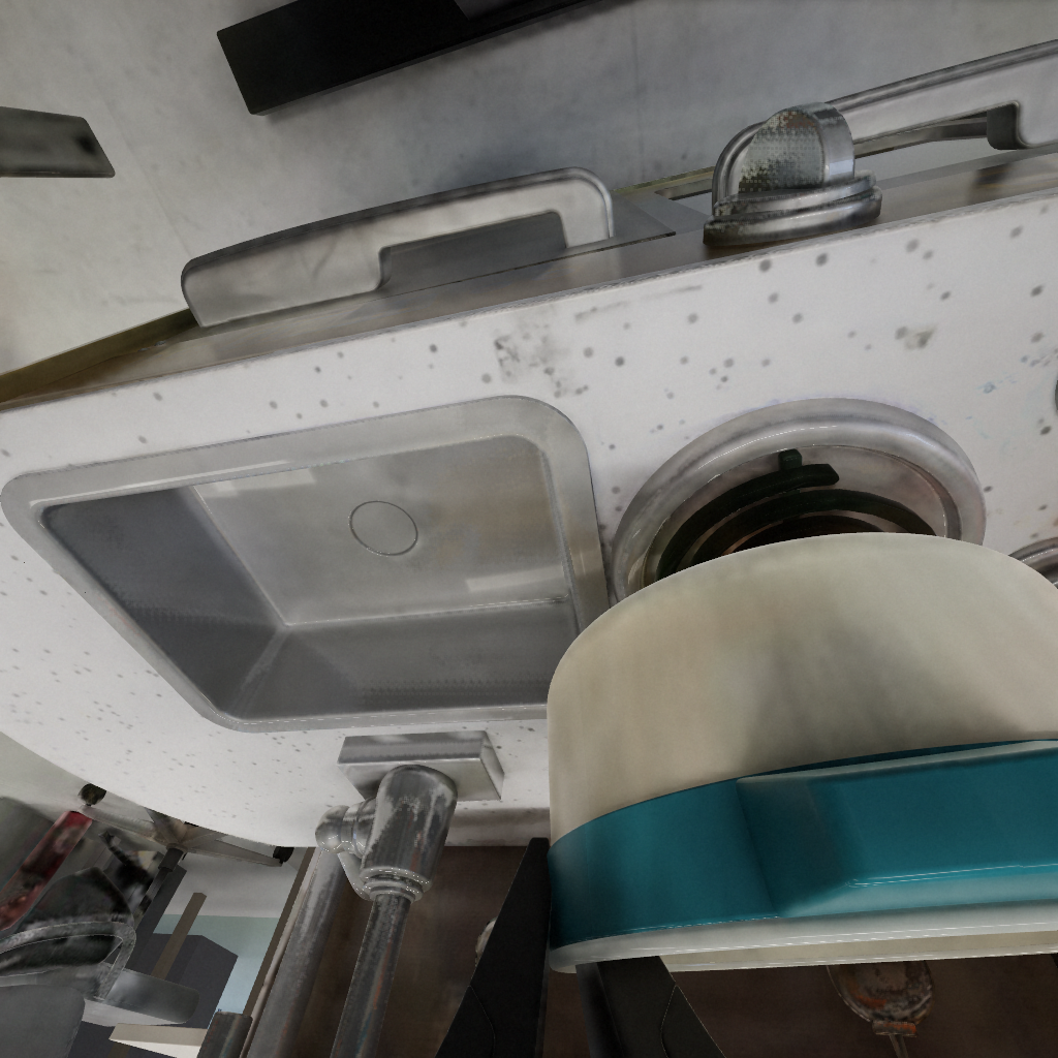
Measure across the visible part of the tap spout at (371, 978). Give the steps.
Physical size ≈ 1.9 cm
Endpoints: (353, 973), (392, 984)
Size in pixels = √((392 - 353)² + (984 - 973)²) = 41 px
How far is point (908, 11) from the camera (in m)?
0.49
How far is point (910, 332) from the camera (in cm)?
14.4
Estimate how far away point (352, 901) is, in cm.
37.7
